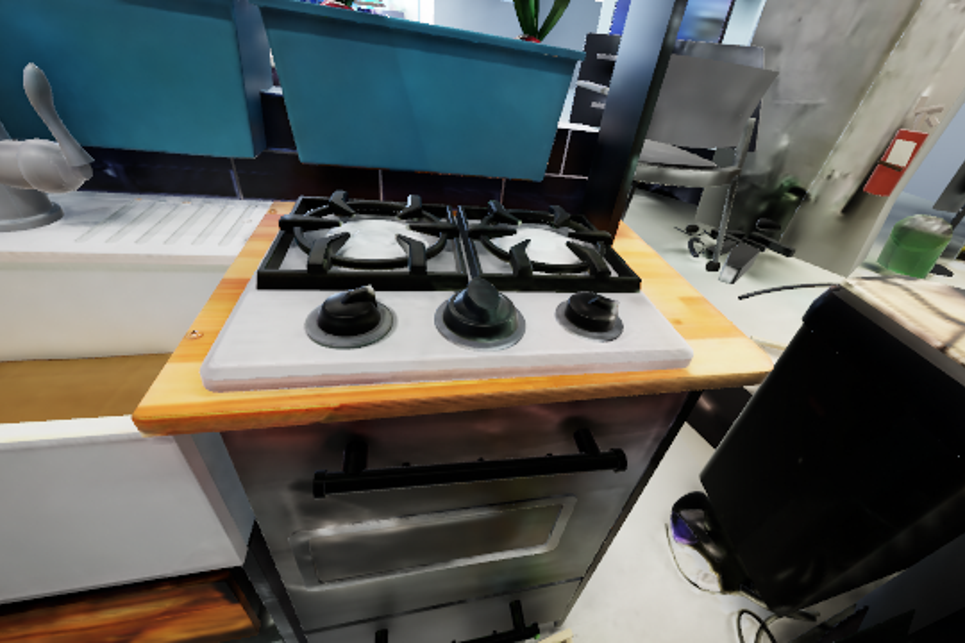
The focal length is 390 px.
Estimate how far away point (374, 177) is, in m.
0.405
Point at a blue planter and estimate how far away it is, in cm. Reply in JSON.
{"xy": [481, 84], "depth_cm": 34.5}
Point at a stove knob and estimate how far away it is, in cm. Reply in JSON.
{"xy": [351, 308], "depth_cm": 22.5}
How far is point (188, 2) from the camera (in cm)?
27.3
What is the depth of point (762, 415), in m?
0.595
